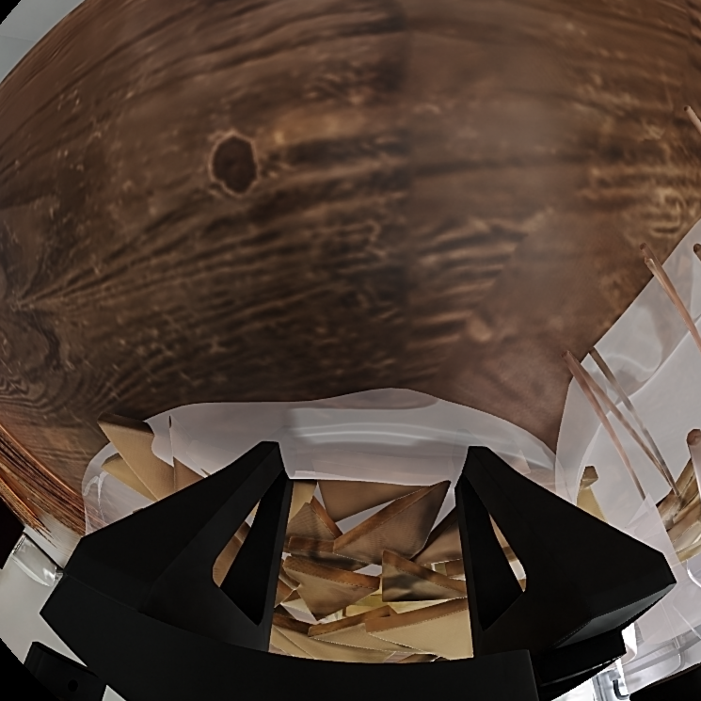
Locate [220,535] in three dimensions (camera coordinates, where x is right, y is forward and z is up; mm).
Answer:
(-26, 57, -36)

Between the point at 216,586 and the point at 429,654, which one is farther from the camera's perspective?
the point at 429,654

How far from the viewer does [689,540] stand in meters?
0.086

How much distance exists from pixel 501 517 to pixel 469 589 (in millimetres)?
38

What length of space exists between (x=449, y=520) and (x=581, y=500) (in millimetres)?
52

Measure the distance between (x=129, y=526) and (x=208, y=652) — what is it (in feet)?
0.095

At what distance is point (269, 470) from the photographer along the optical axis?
85 millimetres

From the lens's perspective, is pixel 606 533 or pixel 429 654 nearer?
pixel 606 533

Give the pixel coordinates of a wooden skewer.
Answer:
(698, 447)

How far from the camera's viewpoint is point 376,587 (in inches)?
4.35

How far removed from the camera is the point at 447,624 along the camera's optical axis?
100 millimetres

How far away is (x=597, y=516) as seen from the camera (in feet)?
0.320

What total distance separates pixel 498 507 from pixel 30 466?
0.294m

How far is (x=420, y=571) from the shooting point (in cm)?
11.0

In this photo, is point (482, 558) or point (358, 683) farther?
point (482, 558)

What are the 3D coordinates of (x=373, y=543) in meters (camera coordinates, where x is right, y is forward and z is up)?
(0.007, 0.114, -0.073)

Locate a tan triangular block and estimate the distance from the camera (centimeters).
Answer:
(125, 440), 11.2 centimeters

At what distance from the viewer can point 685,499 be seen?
0.320 ft

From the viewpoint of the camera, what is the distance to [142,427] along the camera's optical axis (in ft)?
0.376
